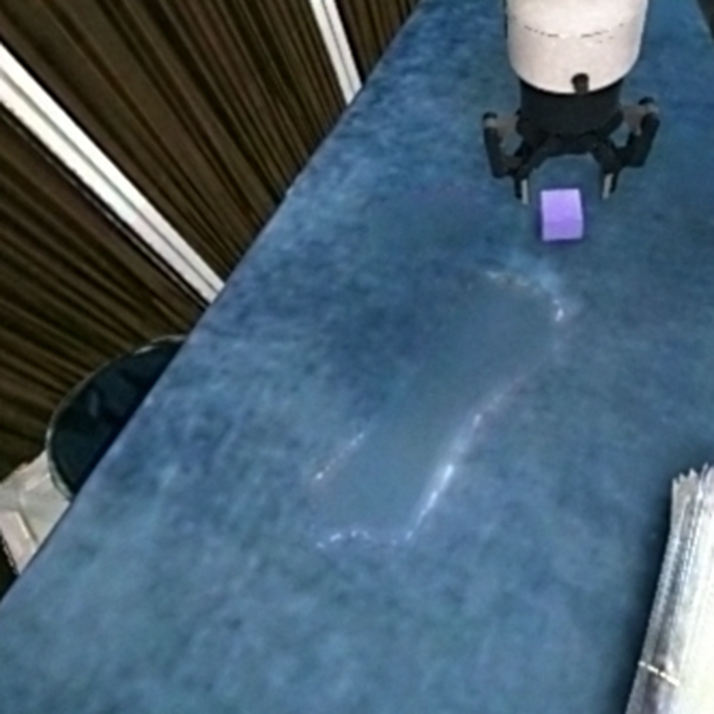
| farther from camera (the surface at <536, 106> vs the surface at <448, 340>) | surface at <448, 340> |
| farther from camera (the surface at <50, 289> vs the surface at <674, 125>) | surface at <50, 289> |
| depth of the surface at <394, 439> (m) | 0.526 |
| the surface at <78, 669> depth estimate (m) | 0.536 |
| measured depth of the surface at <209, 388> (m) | 0.592 |
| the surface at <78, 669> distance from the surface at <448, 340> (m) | 0.385 |
